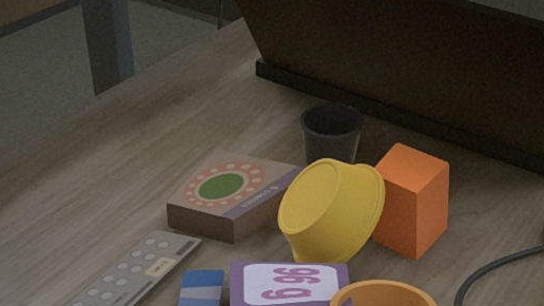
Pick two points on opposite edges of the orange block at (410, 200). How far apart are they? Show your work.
Physical span ≈ 8.7 cm
Endpoints: (409, 257), (412, 148)
Span in the image = √((412 − 409)² + (257 − 148)²) = 109 px
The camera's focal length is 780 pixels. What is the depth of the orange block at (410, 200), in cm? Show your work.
Depth = focal length × physical span ÷ span in the image = 780 × 8.7 ÷ 109 = 62.3 cm
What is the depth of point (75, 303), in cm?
55.1
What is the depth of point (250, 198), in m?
0.623
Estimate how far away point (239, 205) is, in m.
0.616
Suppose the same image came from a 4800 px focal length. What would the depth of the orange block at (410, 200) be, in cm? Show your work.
Depth = focal length × physical span ÷ span in the image = 4800 × 8.7 ÷ 109 = 383.1 cm
